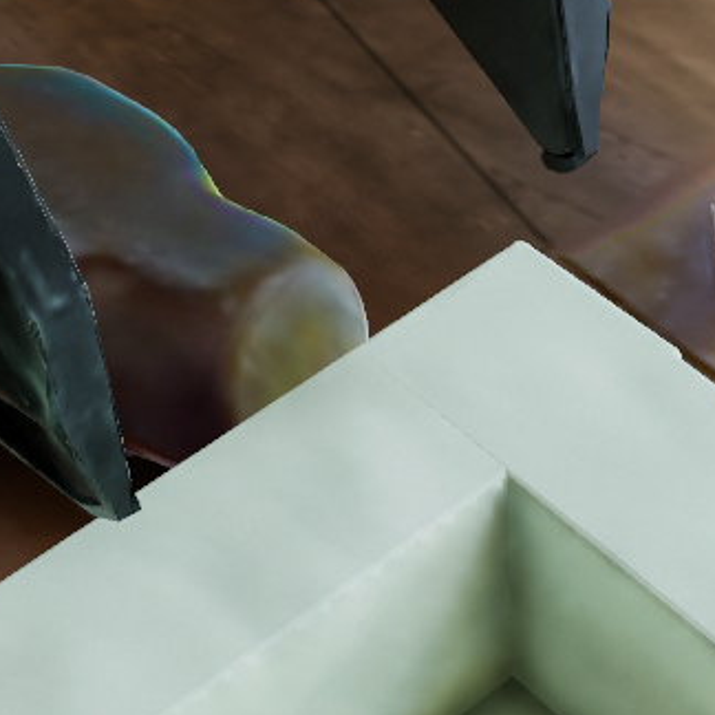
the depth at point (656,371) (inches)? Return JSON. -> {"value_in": 16.7}
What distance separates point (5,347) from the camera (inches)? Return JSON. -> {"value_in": 14.2}
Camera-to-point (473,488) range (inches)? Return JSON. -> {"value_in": 16.2}
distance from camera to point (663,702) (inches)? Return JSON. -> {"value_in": 15.8}
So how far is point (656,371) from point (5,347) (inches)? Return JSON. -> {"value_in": 3.7}
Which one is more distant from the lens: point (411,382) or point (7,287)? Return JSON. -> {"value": "point (411,382)"}
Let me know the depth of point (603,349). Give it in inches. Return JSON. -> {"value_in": 16.9}
